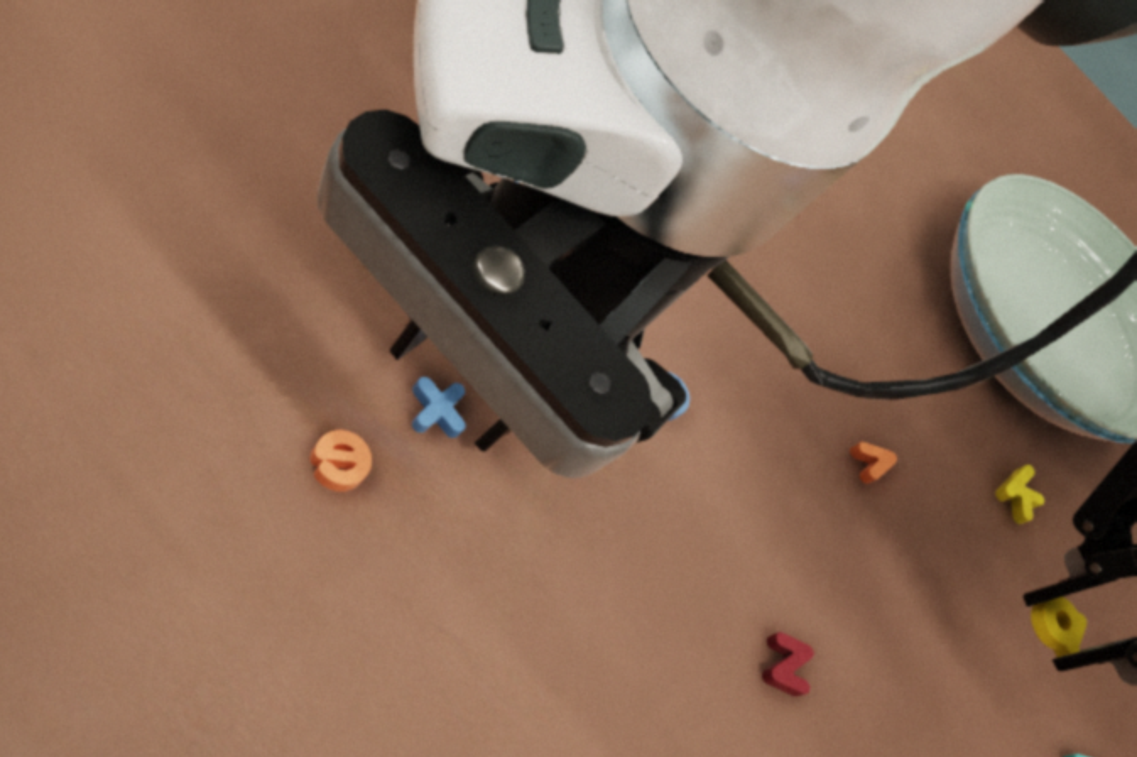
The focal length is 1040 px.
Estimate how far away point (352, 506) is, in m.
0.448
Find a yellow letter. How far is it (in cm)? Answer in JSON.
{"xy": [1063, 637], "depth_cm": 49.3}
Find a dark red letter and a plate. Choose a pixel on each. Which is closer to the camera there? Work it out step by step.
Dark red letter: pixel (777, 673), depth ≈ 49.2 cm
Plate: pixel (980, 326), depth ≈ 63.5 cm
Comparison: 49.2 < 63.5
Closer to the camera: dark red letter
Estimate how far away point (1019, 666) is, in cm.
57.1
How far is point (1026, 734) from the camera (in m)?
0.553
